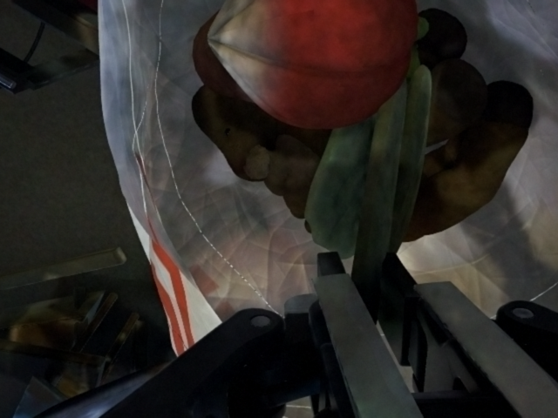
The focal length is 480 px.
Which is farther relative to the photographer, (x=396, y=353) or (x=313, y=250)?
(x=313, y=250)

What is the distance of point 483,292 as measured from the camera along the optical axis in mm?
366

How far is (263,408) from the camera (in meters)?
0.12

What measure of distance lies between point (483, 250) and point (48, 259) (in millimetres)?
1497

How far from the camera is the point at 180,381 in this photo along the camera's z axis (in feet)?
0.31

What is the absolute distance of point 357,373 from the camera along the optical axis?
0.277ft

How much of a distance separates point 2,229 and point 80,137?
0.49 metres

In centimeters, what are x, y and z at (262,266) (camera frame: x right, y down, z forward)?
(-1.3, 4.8, 39.8)

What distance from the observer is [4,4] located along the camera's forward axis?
1.15 meters

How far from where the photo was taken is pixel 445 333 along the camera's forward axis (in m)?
0.11

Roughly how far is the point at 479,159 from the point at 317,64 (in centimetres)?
17.1

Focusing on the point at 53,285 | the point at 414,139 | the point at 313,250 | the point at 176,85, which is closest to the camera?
the point at 414,139

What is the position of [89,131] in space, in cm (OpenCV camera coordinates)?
(-50.2, -20.4, 128.6)

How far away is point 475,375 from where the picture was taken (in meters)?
0.09

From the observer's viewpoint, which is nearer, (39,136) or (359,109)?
(359,109)

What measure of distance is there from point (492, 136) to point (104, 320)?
1618 millimetres

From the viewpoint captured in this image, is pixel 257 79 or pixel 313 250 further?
pixel 313 250

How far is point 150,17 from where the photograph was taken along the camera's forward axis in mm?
281

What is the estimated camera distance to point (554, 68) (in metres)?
0.24

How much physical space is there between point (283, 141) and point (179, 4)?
10.8 cm

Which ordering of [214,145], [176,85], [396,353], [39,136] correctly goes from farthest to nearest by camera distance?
[39,136], [214,145], [176,85], [396,353]

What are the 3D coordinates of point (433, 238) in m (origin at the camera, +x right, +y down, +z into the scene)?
(0.122, 0.023, 0.378)

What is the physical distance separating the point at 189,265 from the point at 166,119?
0.10m
